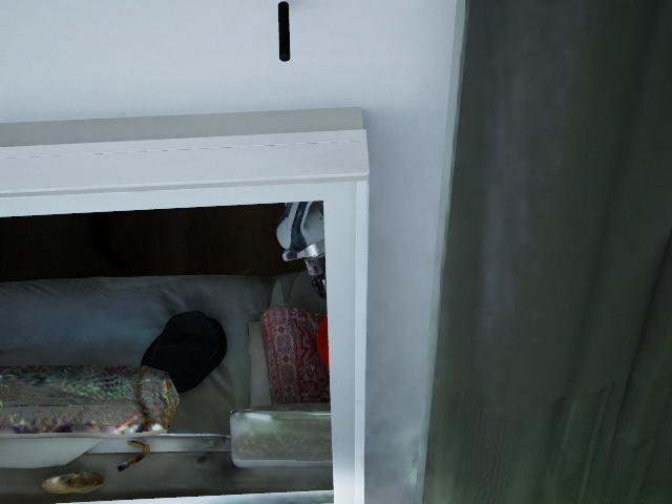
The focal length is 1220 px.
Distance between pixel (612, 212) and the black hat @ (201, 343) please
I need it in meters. It comes to 1.59m.
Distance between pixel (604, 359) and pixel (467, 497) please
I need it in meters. It comes to 0.56m.
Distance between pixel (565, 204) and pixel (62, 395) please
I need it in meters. It comes to 1.42m.
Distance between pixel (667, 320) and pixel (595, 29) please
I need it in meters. It comes to 0.76m.
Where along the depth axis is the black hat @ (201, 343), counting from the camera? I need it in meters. Approximately 3.37m.
